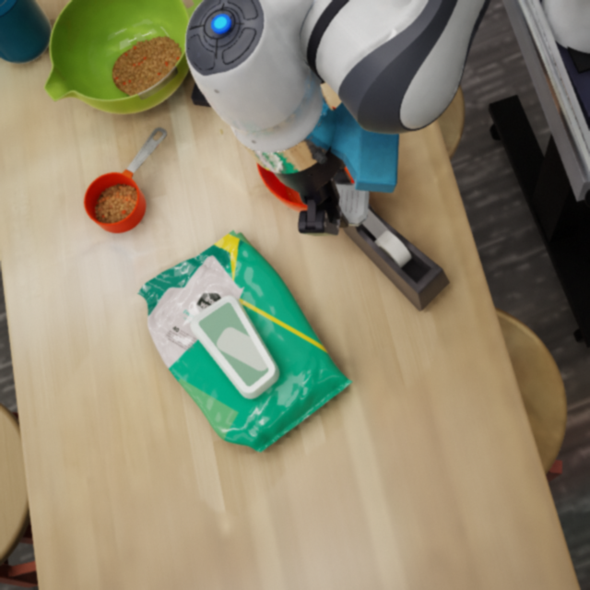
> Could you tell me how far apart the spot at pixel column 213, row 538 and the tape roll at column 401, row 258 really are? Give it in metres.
The distance is about 0.395m.
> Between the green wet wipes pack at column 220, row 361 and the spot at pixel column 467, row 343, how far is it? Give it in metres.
It's about 0.295m.
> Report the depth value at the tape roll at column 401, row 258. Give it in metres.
Approximately 1.021m.
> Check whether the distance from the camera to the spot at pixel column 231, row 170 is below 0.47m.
No
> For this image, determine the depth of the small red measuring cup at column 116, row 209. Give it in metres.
Somewhere near 1.138m.
